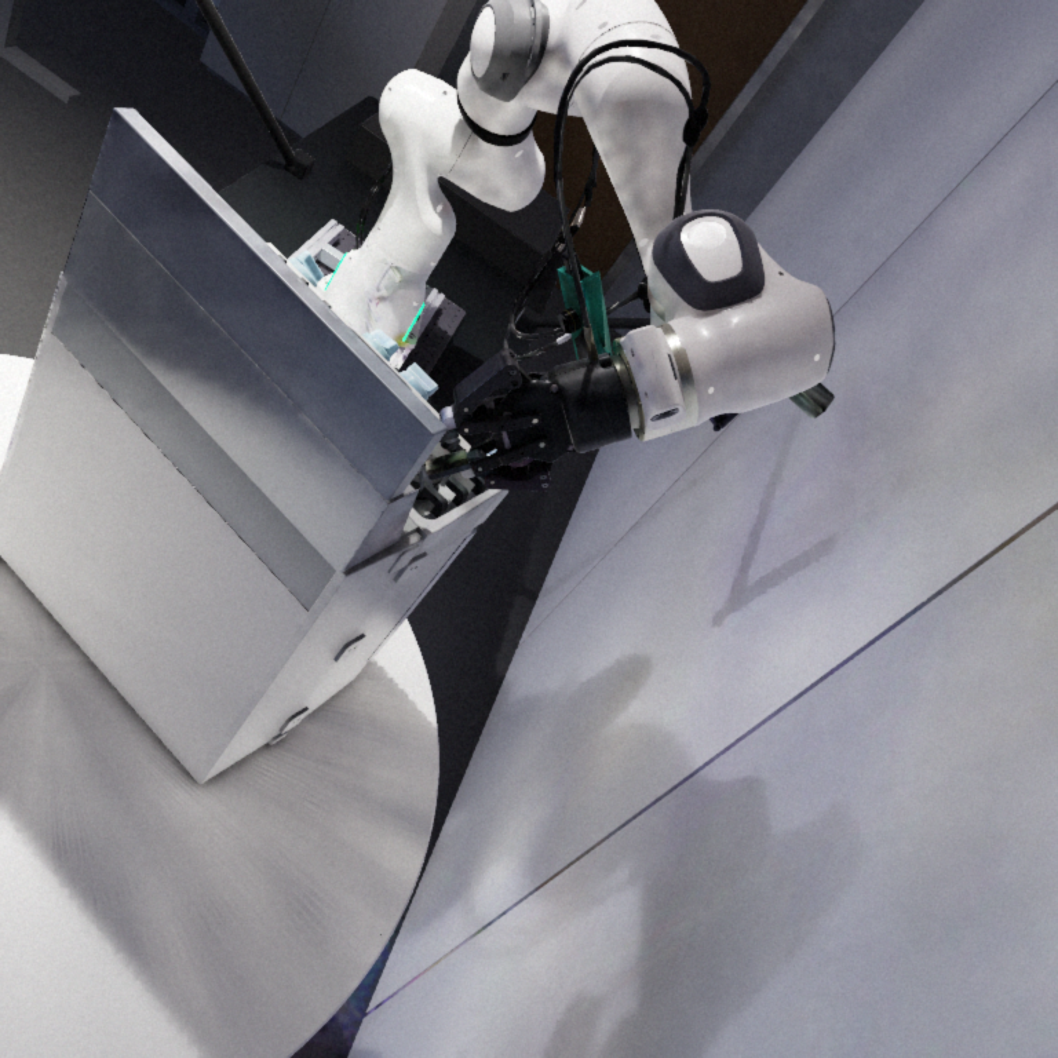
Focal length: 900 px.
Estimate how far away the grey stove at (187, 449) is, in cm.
86.8
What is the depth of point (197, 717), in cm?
88.1
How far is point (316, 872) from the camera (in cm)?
93.3
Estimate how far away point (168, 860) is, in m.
0.860
